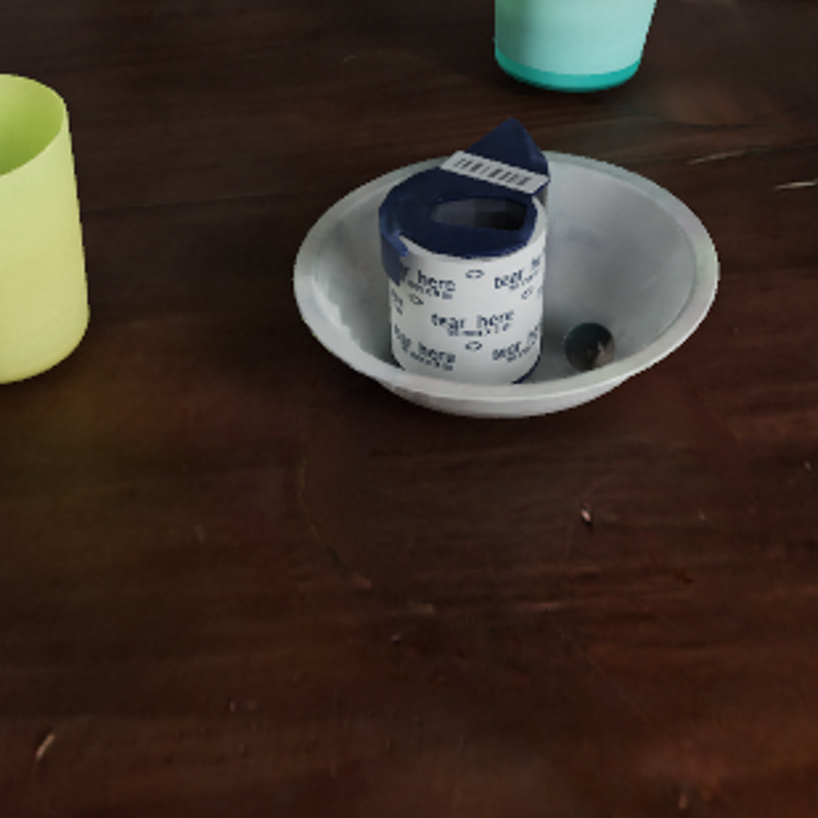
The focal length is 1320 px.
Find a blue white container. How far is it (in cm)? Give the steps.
Location: (469, 313)
Endpoints: (381, 251), (545, 251)
Size in pixels = 545 - 381 = 164 px
True size ≈ 5.0 cm
Depth = focal length × true size / size in pixels = 1320 × 5.0 / 164 = 40.2 cm
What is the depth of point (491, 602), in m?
0.370
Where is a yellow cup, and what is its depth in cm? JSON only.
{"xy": [6, 252], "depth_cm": 41.2}
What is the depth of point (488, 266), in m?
0.395
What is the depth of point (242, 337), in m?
0.467
